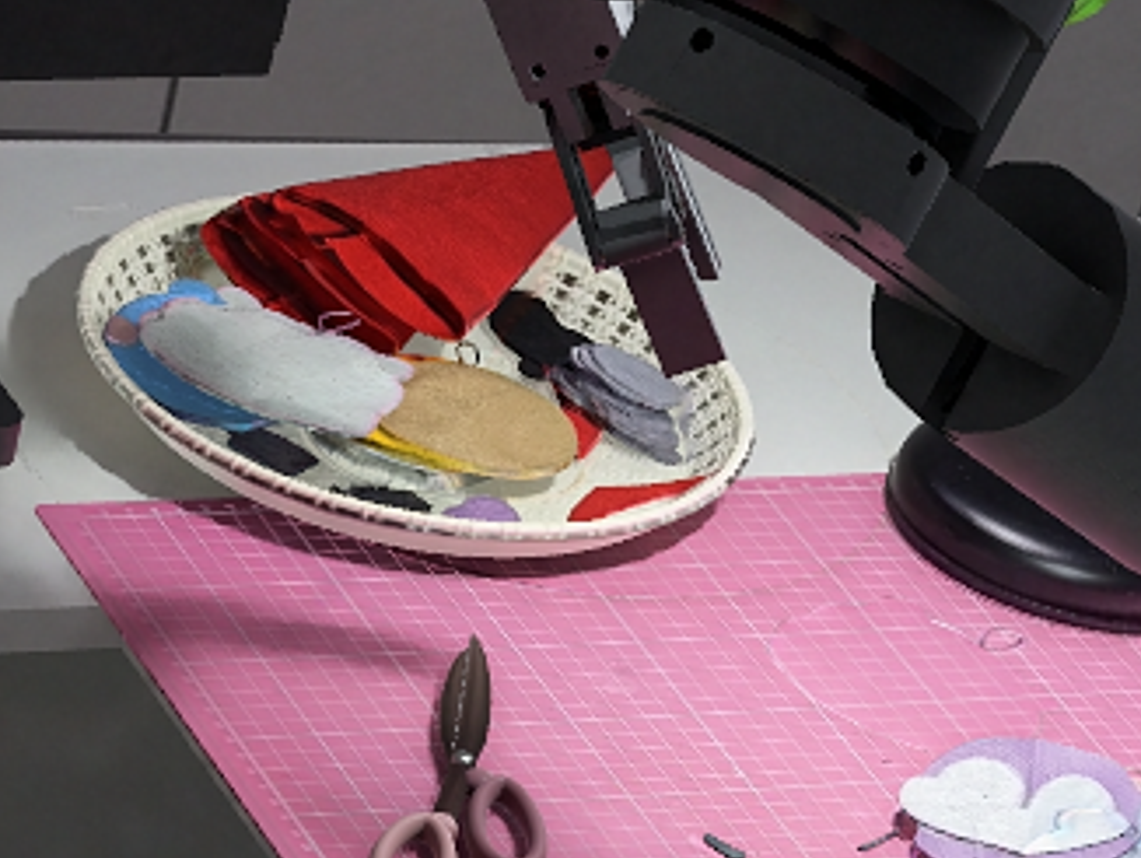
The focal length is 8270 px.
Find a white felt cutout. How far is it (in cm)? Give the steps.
Position in the image: (306, 369)
Opposite edges: (140, 320), (401, 391)
Size in the image = sqrt((401 - 140)^2 + (391 - 320)^2) = 270 px
Physical size: about 10.1 cm
Depth = focal length * physical size / size in the image = 8270 * 10.1 / 270 = 309.4 cm
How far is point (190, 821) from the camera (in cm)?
331.6
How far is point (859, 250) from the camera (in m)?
2.04
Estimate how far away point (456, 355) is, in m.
3.16
